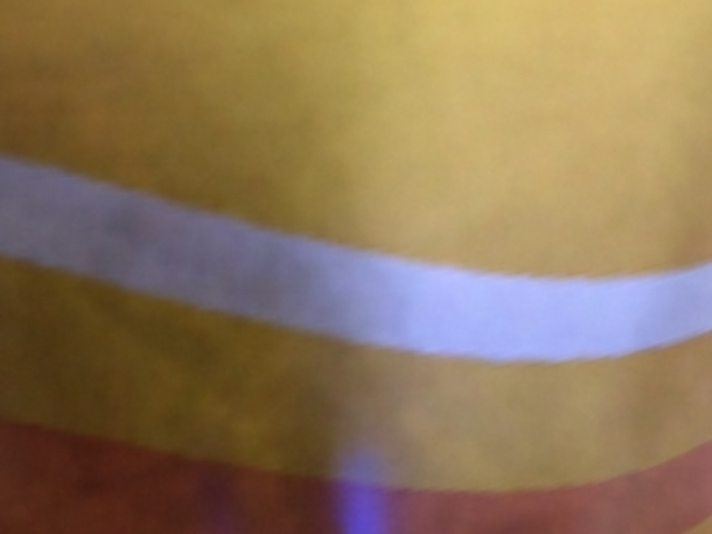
- sensor-to-spot at (676, 31) distance: 23 millimetres
- the spot at (510, 409) depth: 25 millimetres
- the spot at (492, 471) depth value: 26 millimetres
- the spot at (49, 62) camera depth: 21 millimetres
